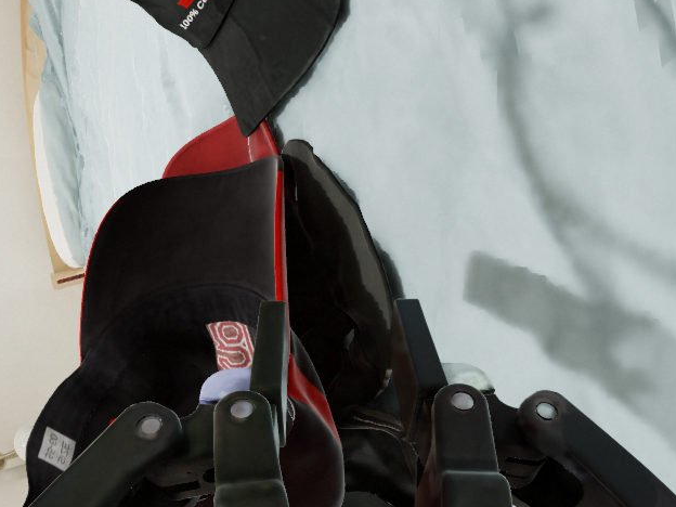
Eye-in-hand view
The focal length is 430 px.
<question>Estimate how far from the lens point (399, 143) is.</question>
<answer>17.4 centimeters</answer>
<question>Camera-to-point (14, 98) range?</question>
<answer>137.8 centimeters</answer>
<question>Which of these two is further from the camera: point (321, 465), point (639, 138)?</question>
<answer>point (321, 465)</answer>
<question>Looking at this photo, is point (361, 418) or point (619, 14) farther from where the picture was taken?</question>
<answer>point (361, 418)</answer>
